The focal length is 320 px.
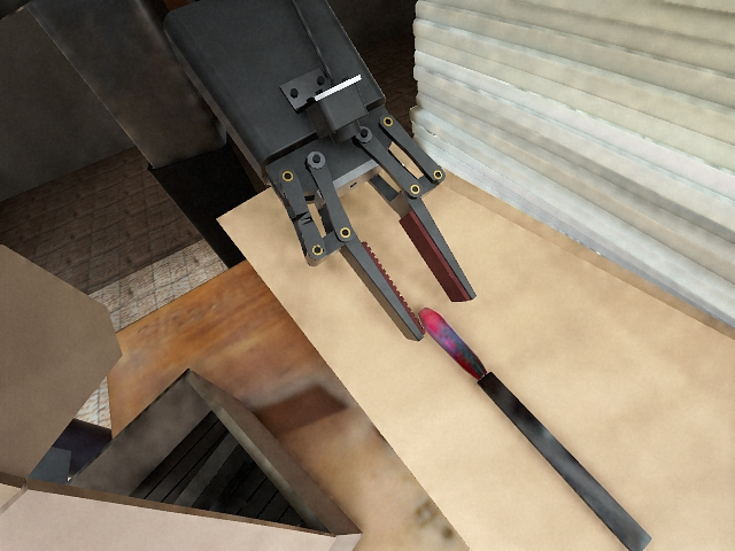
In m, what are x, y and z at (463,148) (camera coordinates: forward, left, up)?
(0.350, -0.103, 0.137)

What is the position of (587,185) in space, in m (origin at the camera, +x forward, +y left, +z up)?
(0.256, -0.173, 0.071)

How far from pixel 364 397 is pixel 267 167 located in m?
0.160

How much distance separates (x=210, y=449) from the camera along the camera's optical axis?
10.68 inches

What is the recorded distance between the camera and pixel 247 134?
18.2cm

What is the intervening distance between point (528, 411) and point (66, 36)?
0.693 m

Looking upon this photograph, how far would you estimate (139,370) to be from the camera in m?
0.367

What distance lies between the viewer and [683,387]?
0.628 ft

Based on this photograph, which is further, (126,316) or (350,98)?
(126,316)

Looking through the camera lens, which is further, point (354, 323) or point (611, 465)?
point (354, 323)

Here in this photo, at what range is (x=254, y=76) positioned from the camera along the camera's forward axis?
18.4 cm

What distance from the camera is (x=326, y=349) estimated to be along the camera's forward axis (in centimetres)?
24.7

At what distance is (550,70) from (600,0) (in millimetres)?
46

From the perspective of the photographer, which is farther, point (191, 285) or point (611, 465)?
point (191, 285)

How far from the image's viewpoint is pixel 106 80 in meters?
0.486

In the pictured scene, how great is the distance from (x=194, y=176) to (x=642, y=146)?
0.660m

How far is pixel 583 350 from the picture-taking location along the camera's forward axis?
214mm
